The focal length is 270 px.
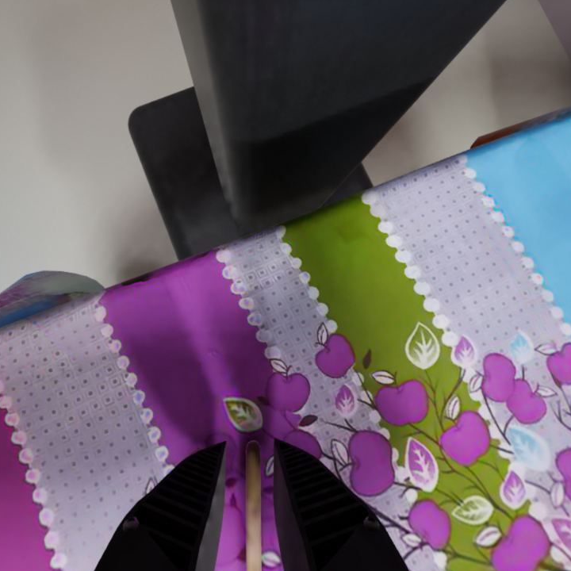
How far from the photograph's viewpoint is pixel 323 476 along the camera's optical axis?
104 millimetres

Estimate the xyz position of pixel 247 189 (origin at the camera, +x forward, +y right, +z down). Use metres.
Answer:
(0.257, -0.043, -0.101)

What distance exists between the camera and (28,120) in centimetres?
67.5

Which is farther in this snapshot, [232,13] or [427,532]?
[427,532]

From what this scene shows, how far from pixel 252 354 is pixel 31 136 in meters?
1.104

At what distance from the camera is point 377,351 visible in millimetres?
139

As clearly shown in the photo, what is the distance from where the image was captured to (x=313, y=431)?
13.4 cm

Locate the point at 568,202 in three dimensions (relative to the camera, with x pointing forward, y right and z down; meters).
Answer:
(0.154, 0.139, -0.046)

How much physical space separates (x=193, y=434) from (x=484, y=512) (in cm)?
13.2

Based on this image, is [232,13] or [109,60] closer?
[232,13]

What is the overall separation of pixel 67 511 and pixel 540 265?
0.811 feet

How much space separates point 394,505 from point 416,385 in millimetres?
52

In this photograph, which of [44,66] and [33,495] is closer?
[33,495]

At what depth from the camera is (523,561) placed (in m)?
0.149

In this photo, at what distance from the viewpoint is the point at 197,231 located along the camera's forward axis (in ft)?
1.731

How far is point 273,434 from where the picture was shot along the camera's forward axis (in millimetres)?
131

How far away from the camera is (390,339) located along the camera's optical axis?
0.459ft
